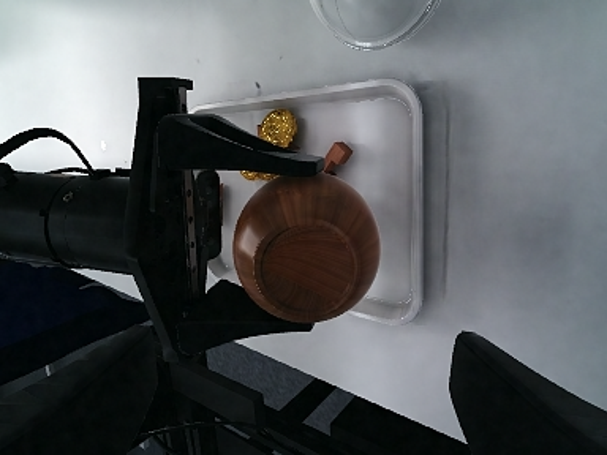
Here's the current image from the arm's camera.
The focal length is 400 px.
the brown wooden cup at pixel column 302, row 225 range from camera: 0.171 m
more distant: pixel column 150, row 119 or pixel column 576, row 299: Pixel column 576, row 299
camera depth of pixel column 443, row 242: 0.274 m
